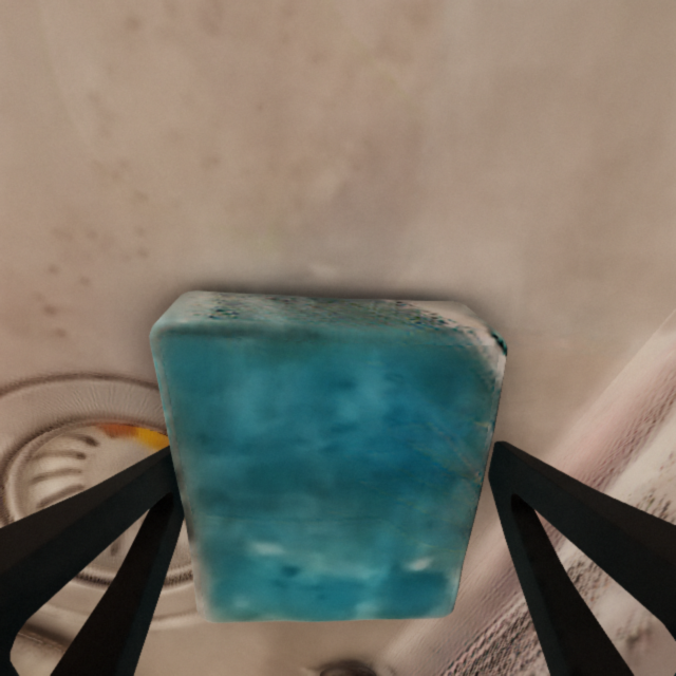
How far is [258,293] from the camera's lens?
0.335 feet

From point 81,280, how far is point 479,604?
18.4 cm

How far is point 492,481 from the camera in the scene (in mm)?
114

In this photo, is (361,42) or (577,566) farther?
(577,566)

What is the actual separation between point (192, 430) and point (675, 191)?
13.5 cm

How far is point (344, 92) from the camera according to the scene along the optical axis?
0.085 metres

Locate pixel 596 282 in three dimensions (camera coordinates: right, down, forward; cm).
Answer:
(7.2, -1.6, 10.7)

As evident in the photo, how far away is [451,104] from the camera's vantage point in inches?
3.44

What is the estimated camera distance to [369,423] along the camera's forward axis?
9.0 centimetres

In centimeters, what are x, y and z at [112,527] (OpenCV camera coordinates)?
(-4.5, 3.8, 7.6)

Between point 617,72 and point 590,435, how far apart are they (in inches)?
4.11

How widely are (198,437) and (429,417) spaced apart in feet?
0.179

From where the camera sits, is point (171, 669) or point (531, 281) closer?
point (531, 281)

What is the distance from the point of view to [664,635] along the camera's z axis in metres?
0.121

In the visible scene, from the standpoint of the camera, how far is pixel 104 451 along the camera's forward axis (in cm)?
14.3

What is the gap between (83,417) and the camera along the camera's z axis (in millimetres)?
116

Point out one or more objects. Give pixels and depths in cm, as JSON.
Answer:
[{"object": "blue sponge", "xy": [376, 469], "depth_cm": 9.6}]

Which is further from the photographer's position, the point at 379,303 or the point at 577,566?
the point at 577,566
